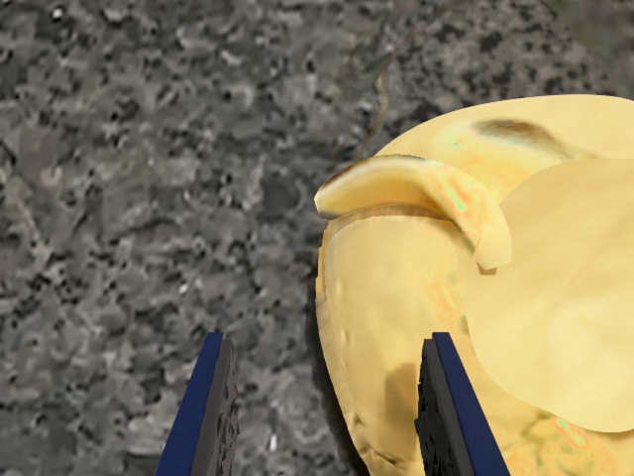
Input: Give me the depth of the surface at (x=236, y=52).
Output: Looks like 30.2cm.
Input: How far does the surface at (x=453, y=131) lie from the point of view of this shot?
Output: The depth is 18.5cm.
Input: Tell me how far into the scene the surface at (x=347, y=463) sits, measured from the camera.
Output: Estimated at 23.0cm.
